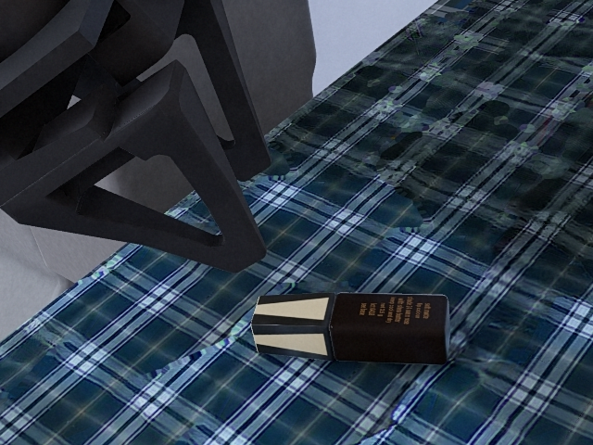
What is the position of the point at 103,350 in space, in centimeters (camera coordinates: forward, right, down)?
(38.7, -7.7, 5.1)

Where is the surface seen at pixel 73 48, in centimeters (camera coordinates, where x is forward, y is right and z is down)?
(24.2, -5.6, -4.3)

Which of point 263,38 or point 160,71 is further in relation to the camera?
point 263,38

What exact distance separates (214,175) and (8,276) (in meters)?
0.639

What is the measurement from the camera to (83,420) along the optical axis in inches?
14.20

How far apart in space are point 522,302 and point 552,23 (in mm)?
217

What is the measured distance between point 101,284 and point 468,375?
16.4 cm

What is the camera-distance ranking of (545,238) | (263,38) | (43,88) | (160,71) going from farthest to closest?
(263,38), (545,238), (43,88), (160,71)

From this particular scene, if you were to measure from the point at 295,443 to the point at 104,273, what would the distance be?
132 mm

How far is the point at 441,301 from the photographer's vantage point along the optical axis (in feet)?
1.149

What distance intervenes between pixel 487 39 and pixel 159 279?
23.4 cm

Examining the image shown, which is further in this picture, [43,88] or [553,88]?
[553,88]

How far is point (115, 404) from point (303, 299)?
0.081 meters

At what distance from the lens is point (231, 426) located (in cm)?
34.8

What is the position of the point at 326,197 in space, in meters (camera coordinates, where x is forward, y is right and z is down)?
(0.442, 0.014, -0.012)

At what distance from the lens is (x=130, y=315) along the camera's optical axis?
401 millimetres

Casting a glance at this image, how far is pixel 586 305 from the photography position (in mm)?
367

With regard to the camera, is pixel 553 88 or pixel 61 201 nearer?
pixel 61 201

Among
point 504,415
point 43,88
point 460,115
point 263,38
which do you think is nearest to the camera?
point 43,88

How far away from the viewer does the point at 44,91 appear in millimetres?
295

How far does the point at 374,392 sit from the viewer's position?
35.0 cm

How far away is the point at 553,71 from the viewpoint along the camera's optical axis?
493 millimetres

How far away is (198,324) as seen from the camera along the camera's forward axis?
15.36 inches
